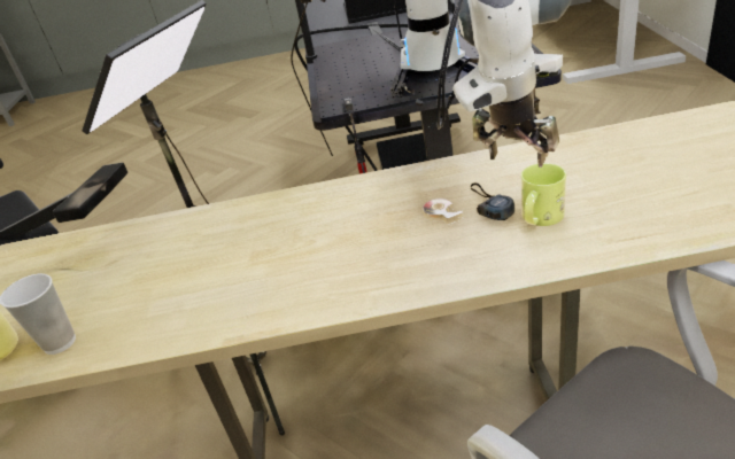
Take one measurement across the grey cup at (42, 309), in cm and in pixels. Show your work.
Real size ≈ 15.2 cm
Opposite edges: (17, 281), (73, 343)
Apparent size = √((73 - 17)² + (343 - 281)²) = 84 px
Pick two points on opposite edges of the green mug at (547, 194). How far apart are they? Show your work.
Real size ≈ 8.1 cm
Opposite edges: (521, 194), (564, 194)
Apparent size = 564 - 521 = 43 px
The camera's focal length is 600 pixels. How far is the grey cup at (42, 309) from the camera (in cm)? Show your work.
Depth = focal length × real size / apparent size = 600 × 15.2 / 84 = 108.6 cm
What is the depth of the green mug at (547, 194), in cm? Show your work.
Depth = focal length × real size / apparent size = 600 × 8.1 / 43 = 113.0 cm
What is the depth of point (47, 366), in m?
1.095
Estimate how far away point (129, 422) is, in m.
1.845
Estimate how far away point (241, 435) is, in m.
1.443
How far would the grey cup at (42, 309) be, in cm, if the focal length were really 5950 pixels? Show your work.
Depth = focal length × real size / apparent size = 5950 × 15.2 / 84 = 1076.7 cm
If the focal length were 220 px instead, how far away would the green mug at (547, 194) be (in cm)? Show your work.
Depth = focal length × real size / apparent size = 220 × 8.1 / 43 = 41.4 cm
